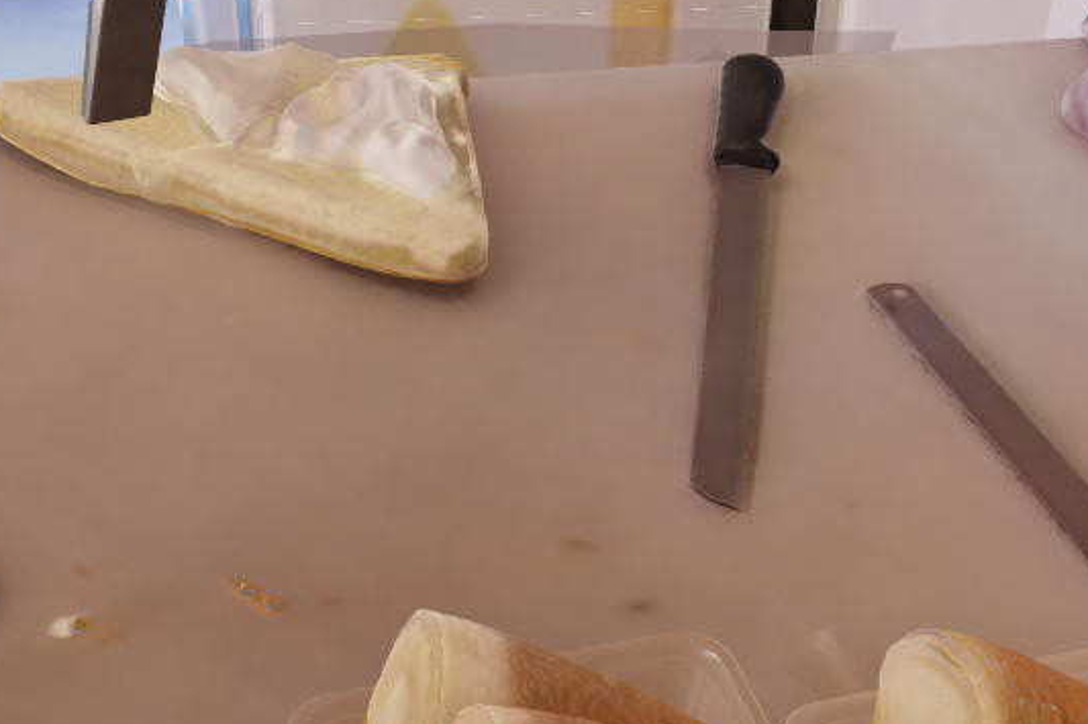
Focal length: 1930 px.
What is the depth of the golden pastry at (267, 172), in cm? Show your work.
Physical size ≈ 14.8 cm
Edges: (133, 172), (477, 172)
Size in pixels = 477 - 133 = 344 px
Depth = focal length * physical size / size in pixels = 1930 * 14.8 / 344 = 83.0 cm
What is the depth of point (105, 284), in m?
0.763
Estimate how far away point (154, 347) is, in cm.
72.9
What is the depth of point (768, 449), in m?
0.712
